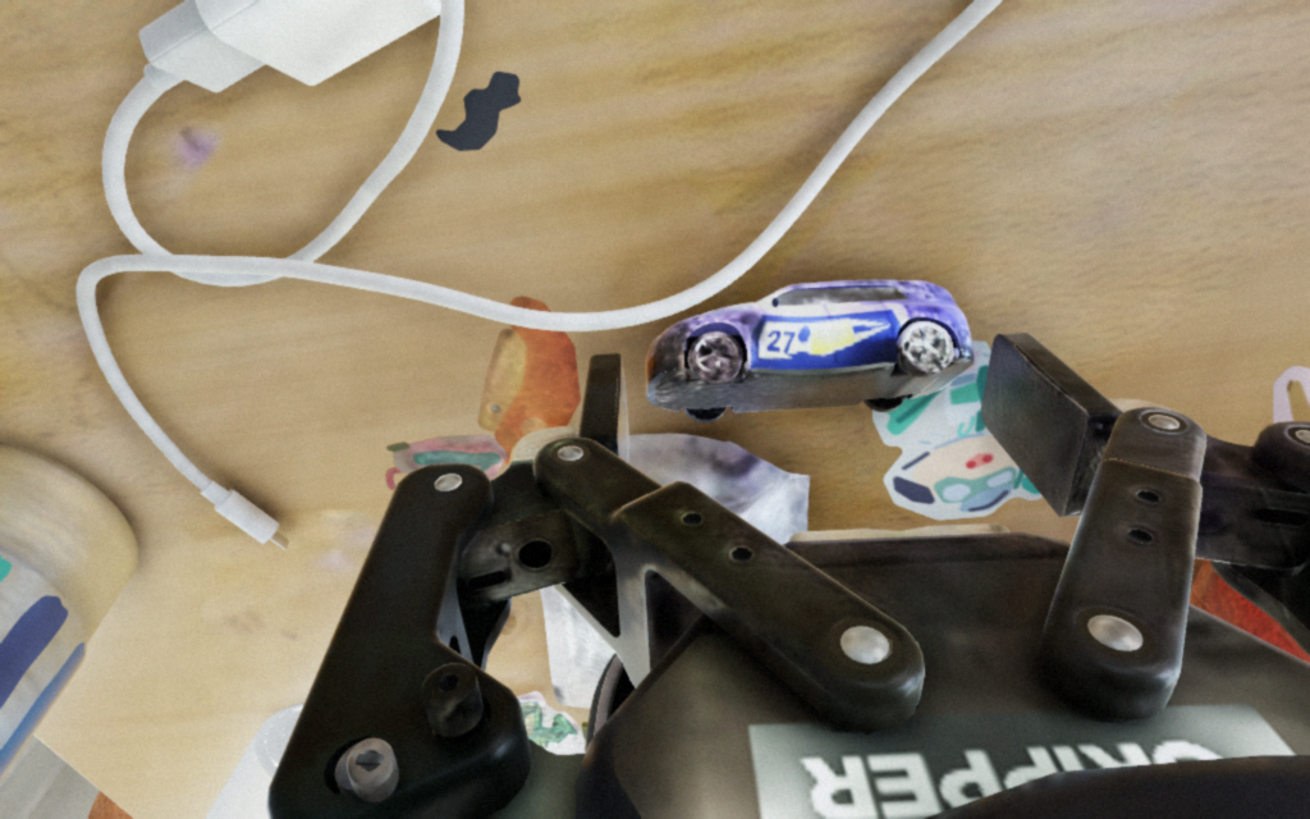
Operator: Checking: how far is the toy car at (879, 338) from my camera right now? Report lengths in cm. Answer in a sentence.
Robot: The estimated depth of the toy car at (879, 338) from the camera is 14.8 centimetres.
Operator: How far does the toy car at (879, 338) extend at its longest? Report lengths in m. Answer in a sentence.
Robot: The true length of the toy car at (879, 338), not its pixel size, is 0.066 metres.
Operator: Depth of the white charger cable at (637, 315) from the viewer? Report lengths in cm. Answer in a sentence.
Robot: The white charger cable at (637, 315) has a depth from the camera of 14.5 centimetres.
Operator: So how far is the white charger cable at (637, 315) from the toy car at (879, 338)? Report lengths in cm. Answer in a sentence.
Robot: The estimated distance from the toy car at (879, 338) to the white charger cable at (637, 315) is 4.9 centimetres.
